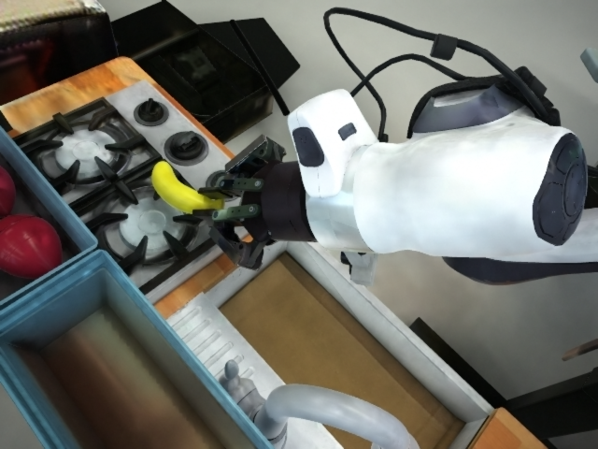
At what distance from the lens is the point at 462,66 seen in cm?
173.9

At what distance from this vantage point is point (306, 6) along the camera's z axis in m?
1.803

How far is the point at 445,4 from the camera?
6.421 feet

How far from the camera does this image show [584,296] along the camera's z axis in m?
1.262

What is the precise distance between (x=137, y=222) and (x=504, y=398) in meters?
0.948

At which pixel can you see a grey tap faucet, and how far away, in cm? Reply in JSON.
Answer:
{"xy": [387, 429], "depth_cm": 26.1}

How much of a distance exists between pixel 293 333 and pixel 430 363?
6.98 inches

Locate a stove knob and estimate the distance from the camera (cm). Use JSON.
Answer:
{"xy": [182, 141], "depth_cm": 57.5}

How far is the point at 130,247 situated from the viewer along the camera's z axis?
51.0cm

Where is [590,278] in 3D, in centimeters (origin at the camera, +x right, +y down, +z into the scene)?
(86.0, 15.8, 129.8)

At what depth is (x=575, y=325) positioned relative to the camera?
3.967 ft

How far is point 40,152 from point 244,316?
1.087 ft

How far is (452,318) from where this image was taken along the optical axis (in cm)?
116.8

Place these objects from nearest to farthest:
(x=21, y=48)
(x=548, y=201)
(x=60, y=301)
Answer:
(x=548, y=201)
(x=60, y=301)
(x=21, y=48)

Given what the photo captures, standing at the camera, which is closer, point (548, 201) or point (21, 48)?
point (548, 201)

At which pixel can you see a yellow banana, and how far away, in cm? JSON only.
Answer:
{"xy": [172, 192], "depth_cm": 48.0}

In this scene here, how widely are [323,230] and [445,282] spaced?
3.189 feet

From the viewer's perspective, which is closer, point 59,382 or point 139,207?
point 59,382

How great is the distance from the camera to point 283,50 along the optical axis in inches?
63.71

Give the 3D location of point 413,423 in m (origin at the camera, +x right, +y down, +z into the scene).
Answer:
(0.143, 0.248, 0.550)
